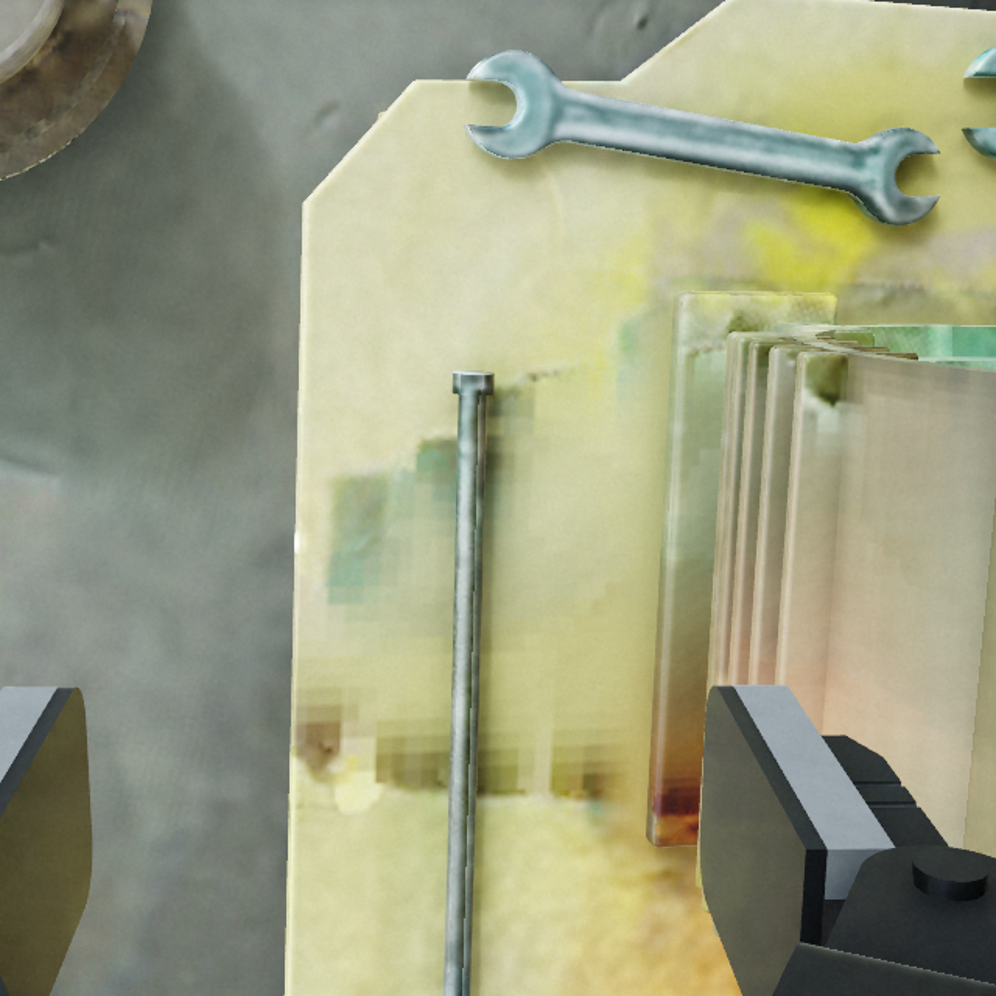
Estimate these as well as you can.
Measured at the fingertips, my distance to the long steel bolt at (x=469, y=461) is 17.1 centimeters.
Pixel (x=94, y=167) lies roughly 22.9 centimeters from the fingertips.
Along the tool axis, pixel (x=338, y=469) sits beyond the tool tip by 17.1 centimeters.
To grasp pixel (x=338, y=469), the jaws have to slide left.
